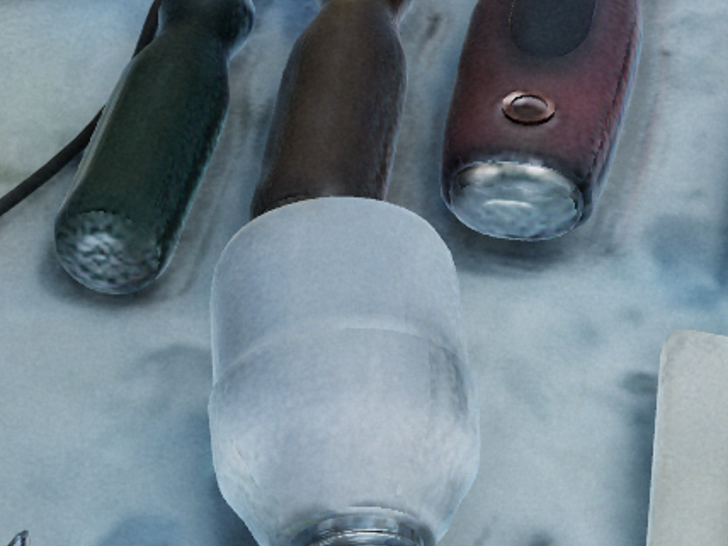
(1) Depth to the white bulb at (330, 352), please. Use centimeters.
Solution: approx. 94.4 centimeters
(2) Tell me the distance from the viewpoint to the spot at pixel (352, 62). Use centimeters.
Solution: approx. 105.3 centimeters
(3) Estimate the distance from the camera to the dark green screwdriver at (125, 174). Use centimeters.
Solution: approx. 102.7 centimeters
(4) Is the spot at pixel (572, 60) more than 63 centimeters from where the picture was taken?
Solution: yes
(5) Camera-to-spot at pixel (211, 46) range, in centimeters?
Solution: approx. 106.8 centimeters
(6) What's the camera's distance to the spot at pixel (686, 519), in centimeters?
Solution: approx. 96.3 centimeters
